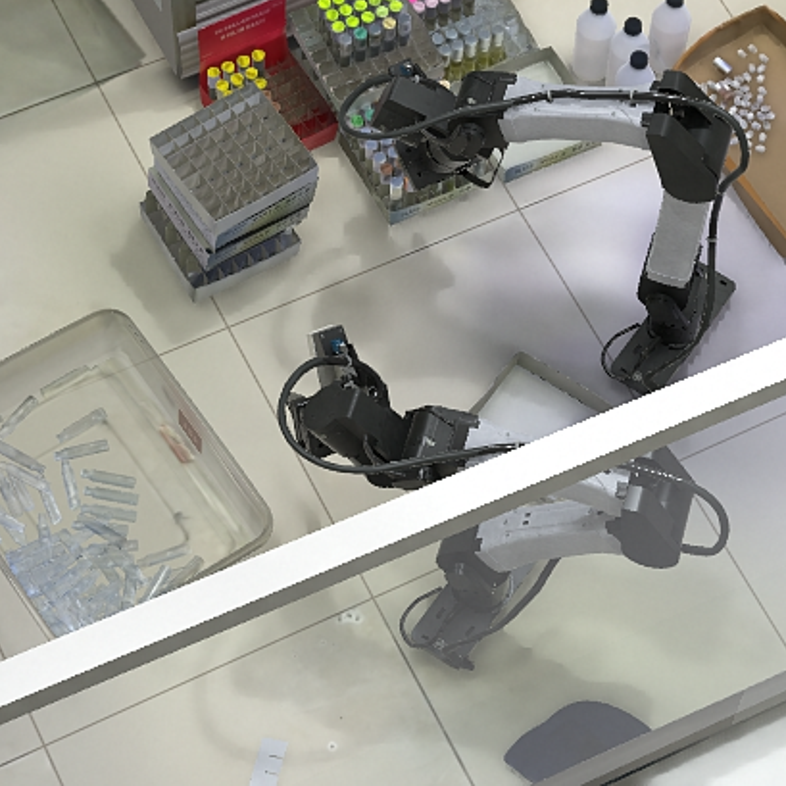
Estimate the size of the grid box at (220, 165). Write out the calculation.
Actual size ~ 15.4 cm
Edges: (178, 189), (290, 126)
Size in pixels = sqrt((290 - 178)**2 + (189 - 126)**2) = 129 px
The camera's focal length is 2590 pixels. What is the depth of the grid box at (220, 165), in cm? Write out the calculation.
Distance from the camera = focal length * actual size / size in pixels = 2590 * 15.4 / 129 = 309.2 cm
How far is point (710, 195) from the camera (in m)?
2.88
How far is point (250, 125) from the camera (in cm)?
312.1
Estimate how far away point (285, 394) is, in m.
2.71
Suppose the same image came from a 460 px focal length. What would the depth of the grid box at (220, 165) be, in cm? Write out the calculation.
Distance from the camera = focal length * actual size / size in pixels = 460 * 15.4 / 129 = 54.9 cm
